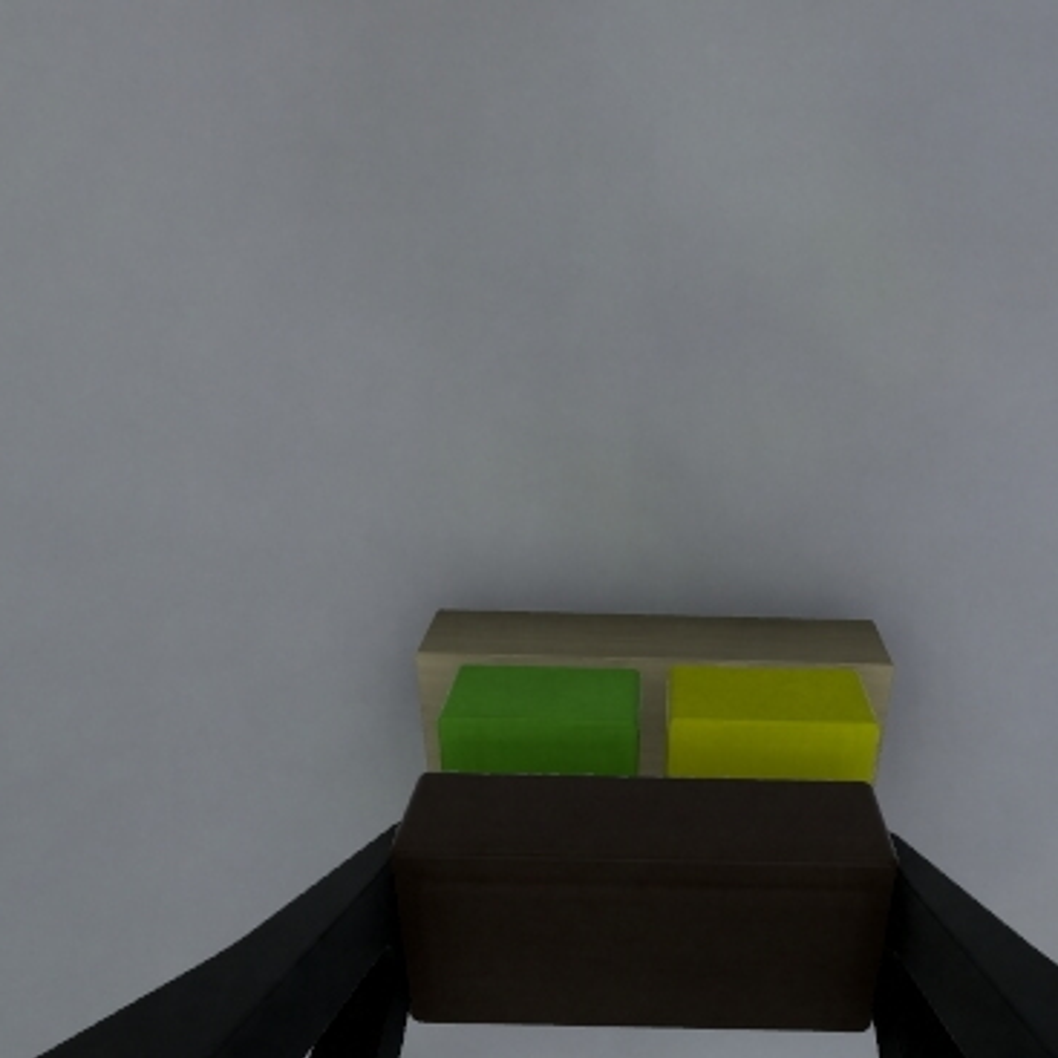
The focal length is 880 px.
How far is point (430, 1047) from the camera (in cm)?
19.4
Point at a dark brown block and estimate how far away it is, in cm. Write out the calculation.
Pixel: (514, 889)
Opposite edges: (398, 896), (890, 907)
Apparent size = √((890 - 398)² + (907 - 896)²) = 492 px
True size ≈ 5.6 cm
Depth = focal length · true size / apparent size = 880 · 5.6 / 492 = 10.0 cm
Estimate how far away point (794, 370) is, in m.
0.130
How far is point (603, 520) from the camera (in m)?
0.140
